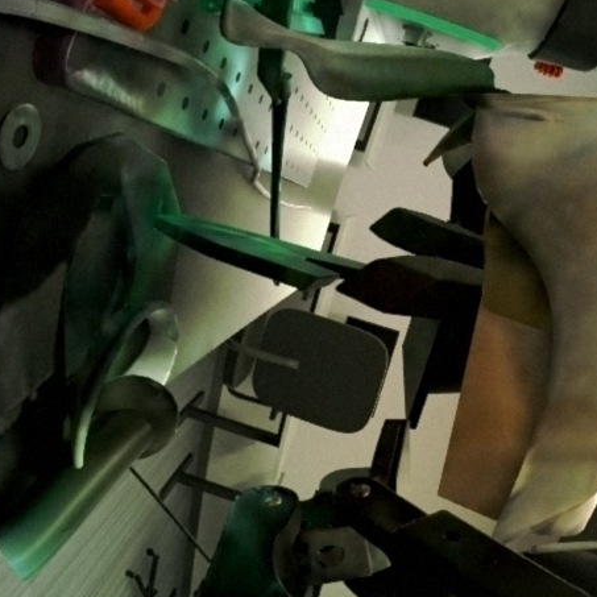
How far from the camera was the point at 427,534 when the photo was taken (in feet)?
0.28

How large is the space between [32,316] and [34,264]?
0.02 m

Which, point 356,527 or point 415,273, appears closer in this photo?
point 356,527

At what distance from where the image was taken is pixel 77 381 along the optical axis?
7.87 inches

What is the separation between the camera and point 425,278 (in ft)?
0.49

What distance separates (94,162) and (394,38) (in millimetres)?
237

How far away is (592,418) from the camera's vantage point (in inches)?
5.22

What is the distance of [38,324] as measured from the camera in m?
0.16

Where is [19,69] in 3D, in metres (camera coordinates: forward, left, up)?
(0.129, 0.082, 0.062)

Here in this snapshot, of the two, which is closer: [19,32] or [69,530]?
[19,32]

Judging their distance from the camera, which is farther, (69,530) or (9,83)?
(69,530)

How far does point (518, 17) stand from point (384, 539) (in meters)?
0.25

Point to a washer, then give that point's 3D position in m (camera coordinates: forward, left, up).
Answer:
(21,154), at (0.142, 0.084, 0.041)

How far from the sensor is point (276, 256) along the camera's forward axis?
0.19 m

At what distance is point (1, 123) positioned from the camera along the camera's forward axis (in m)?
0.13

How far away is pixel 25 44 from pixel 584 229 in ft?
0.52

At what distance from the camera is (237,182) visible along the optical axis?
371mm

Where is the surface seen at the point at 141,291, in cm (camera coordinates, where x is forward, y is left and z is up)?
(25.8, 7.8, 0.3)
